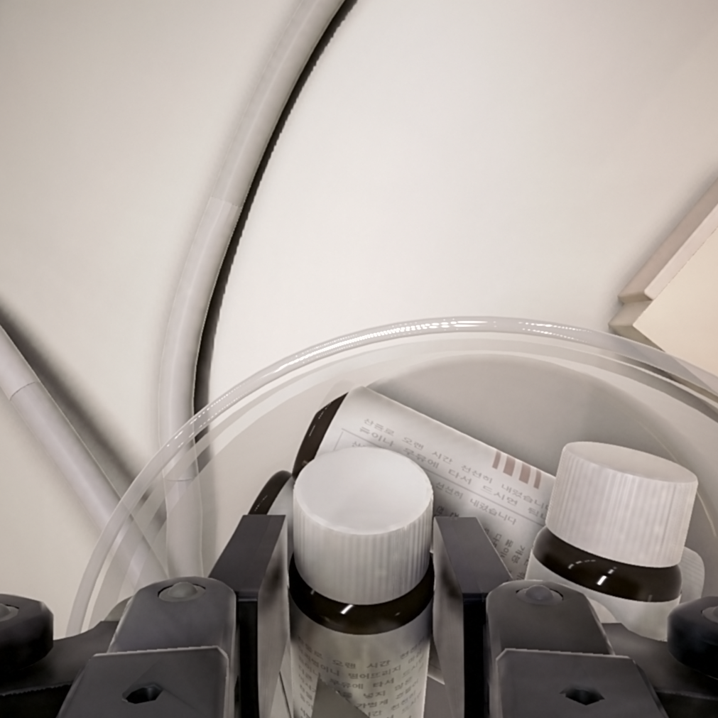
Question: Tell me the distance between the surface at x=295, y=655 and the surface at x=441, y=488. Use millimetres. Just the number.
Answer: 39

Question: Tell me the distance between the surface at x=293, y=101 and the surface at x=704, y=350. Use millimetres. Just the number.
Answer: 98

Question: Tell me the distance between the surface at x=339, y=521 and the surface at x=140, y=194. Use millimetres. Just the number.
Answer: 101

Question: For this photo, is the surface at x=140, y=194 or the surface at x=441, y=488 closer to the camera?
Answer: surface at x=441, y=488

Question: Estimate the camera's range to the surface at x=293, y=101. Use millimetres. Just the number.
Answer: 167

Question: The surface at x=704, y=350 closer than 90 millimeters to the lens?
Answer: Nope

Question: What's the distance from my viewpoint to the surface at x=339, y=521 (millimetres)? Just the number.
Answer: 108

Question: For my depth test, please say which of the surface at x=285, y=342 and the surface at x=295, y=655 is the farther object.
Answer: surface at x=285, y=342

